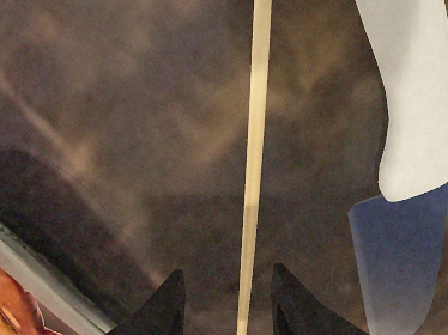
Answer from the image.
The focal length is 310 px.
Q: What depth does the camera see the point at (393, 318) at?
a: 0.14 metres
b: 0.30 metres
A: a
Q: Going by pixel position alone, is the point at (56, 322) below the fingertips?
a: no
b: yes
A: b
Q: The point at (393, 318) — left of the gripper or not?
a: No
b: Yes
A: a
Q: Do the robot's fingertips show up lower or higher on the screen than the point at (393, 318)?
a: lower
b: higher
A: b
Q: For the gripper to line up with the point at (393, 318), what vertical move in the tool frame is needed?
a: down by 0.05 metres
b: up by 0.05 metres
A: a
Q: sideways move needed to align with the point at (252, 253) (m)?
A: Right by 0.01 metres
